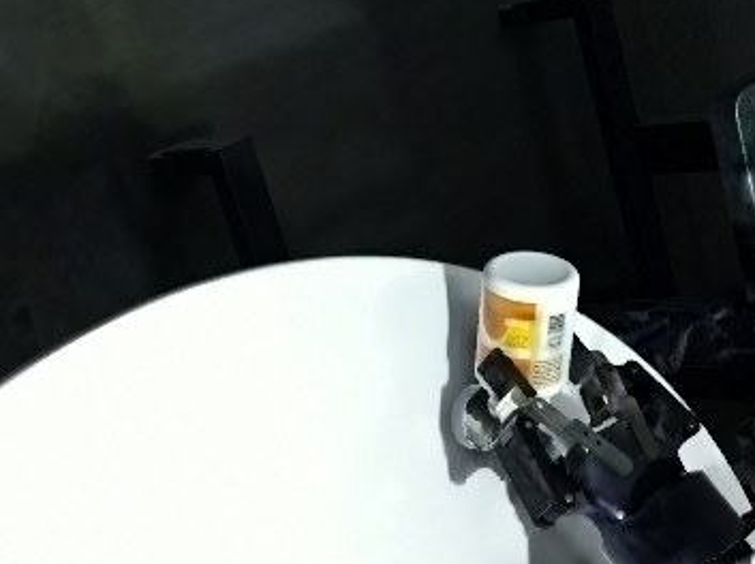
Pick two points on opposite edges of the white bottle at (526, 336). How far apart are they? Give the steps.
True size ≈ 5.5 cm
Opposite edges: (479, 333), (573, 340)
Size in the image = √((573 − 479)² + (340 − 333)²) = 94 px
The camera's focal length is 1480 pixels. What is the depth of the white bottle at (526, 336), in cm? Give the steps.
Distance = focal length × true size / size in the image = 1480 × 5.5 / 94 = 86.6 cm
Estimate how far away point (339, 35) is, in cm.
216.4
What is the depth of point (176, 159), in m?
1.903
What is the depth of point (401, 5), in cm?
223.7
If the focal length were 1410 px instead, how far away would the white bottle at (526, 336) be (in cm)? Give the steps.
Distance = focal length × true size / size in the image = 1410 × 5.5 / 94 = 82.5 cm
